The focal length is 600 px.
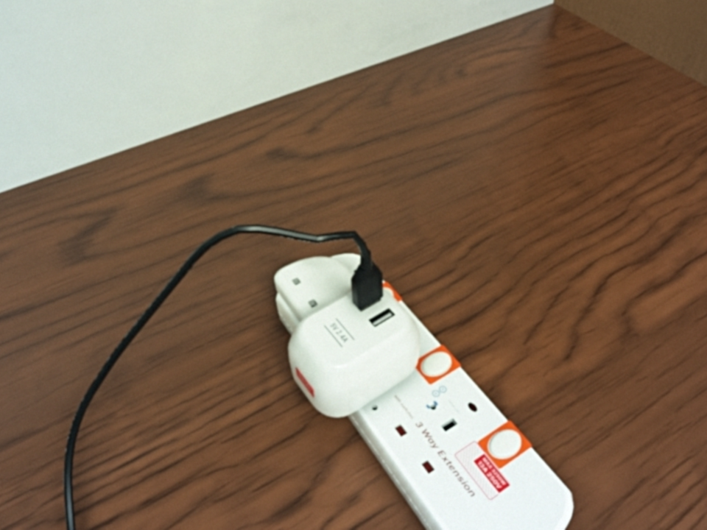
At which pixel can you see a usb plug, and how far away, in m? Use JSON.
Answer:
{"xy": [367, 290], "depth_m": 0.292}

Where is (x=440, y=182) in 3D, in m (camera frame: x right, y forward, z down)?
(0.067, 0.464, -0.064)

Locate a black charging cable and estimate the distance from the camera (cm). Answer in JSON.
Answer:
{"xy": [132, 336], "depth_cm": 27.5}

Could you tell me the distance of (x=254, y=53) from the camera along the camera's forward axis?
0.51 metres

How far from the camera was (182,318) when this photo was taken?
0.38 m

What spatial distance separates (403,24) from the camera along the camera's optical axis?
1.864ft

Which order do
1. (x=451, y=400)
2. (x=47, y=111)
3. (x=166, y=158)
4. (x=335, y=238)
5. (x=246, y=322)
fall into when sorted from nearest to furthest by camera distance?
1. (x=335, y=238)
2. (x=451, y=400)
3. (x=246, y=322)
4. (x=47, y=111)
5. (x=166, y=158)

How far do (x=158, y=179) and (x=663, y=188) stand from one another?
1.280 ft

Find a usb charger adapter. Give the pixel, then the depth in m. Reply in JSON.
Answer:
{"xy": [371, 352], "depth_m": 0.287}

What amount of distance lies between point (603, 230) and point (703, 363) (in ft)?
0.38

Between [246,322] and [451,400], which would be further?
[246,322]

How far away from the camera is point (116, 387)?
0.35m

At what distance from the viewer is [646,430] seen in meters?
0.33

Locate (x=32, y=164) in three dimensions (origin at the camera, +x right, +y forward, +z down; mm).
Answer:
(-247, 467, -78)

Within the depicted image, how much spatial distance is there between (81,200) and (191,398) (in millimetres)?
204

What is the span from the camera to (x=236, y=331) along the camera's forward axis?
37.6 cm

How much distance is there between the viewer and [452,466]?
0.29 m

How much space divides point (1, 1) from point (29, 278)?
180mm

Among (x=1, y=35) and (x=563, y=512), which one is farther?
(x=1, y=35)

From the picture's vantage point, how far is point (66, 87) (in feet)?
1.46
